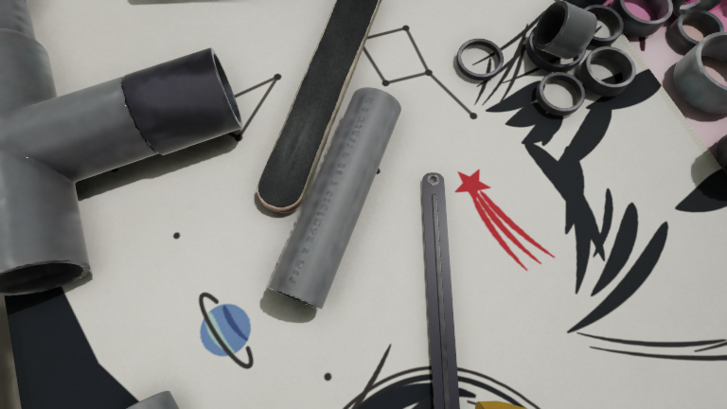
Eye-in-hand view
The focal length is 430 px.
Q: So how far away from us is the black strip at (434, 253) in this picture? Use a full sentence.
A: The photo places the black strip at (434, 253) at a depth of 176 millimetres.
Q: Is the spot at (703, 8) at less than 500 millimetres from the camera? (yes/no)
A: Yes.
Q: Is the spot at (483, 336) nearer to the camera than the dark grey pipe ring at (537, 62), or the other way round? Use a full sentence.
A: Comparing the dark grey pipe ring at (537, 62) with the spot at (483, 336), the nearer to the camera is the spot at (483, 336).
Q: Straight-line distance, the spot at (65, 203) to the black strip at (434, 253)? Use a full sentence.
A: distance from the spot at (65, 203) to the black strip at (434, 253) is roughly 143 millimetres
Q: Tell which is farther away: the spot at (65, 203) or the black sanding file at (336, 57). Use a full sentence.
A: As for the spot at (65, 203) and the black sanding file at (336, 57), the farther away is the black sanding file at (336, 57).
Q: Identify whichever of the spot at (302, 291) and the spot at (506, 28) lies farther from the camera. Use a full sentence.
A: Of the spot at (302, 291) and the spot at (506, 28), the more distant from the viewpoint is the spot at (506, 28).
